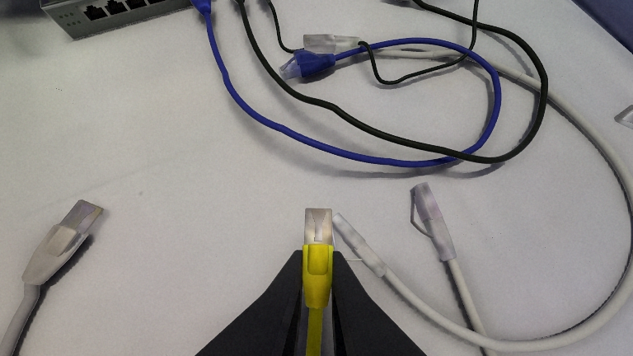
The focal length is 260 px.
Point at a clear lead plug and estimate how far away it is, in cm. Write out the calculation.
Location: (429, 220)
Edges: (412, 187), (444, 261)
Apparent span = √((444 - 412)² + (261 - 187)²) = 81 px
True span ≈ 4.3 cm
Depth = focal length · true span / apparent span = 260 · 4.3 / 81 = 13.8 cm
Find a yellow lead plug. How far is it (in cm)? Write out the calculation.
Location: (315, 273)
Edges: (318, 208), (318, 309)
Apparent span = 309 - 208 = 101 px
True span ≈ 3.9 cm
Depth = focal length · true span / apparent span = 260 · 3.9 / 101 = 10.0 cm
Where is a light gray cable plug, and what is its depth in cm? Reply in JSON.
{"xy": [52, 256], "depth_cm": 13.0}
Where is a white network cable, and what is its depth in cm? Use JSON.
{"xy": [562, 339], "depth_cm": 12.9}
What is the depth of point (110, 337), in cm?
12.9
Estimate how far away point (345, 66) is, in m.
0.190
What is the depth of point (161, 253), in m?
0.143
